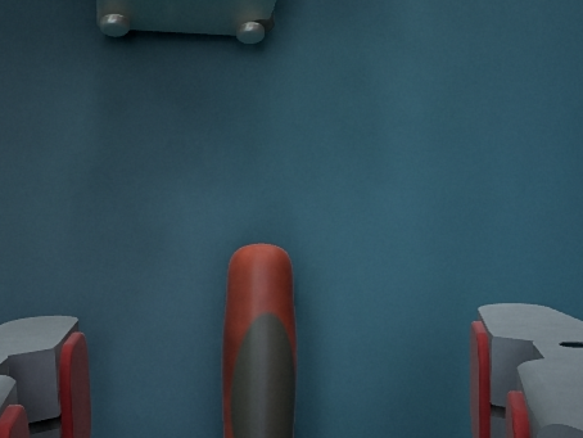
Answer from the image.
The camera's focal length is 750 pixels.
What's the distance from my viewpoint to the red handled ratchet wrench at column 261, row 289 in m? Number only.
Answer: 0.239
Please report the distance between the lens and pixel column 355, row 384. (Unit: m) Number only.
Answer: 0.264
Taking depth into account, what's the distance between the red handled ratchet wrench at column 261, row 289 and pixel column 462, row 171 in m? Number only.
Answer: 0.110
